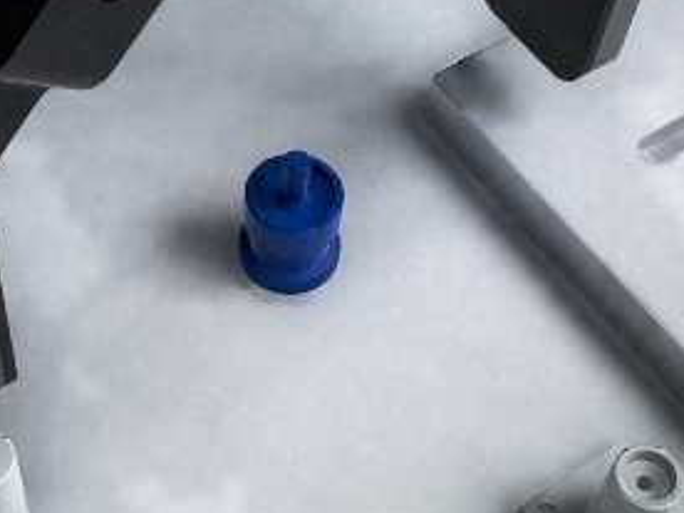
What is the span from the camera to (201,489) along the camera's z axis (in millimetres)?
190

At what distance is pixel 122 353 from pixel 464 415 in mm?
46

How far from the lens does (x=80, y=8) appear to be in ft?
0.396

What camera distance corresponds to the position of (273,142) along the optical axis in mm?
221

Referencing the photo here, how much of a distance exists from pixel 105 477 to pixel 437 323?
50 mm

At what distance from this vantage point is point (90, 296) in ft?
0.670

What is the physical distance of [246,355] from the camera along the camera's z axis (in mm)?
201

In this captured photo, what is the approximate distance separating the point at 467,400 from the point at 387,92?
5.2 cm

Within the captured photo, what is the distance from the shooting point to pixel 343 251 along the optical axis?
212mm

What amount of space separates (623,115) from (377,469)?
0.063 m

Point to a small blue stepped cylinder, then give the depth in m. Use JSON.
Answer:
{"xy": [283, 258], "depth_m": 0.202}

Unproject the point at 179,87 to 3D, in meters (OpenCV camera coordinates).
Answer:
(-0.024, -0.025, 0.226)

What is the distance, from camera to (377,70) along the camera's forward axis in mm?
230

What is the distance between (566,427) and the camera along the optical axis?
20.0cm

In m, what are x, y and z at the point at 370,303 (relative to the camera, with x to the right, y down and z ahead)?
(0.004, 0.006, 0.208)
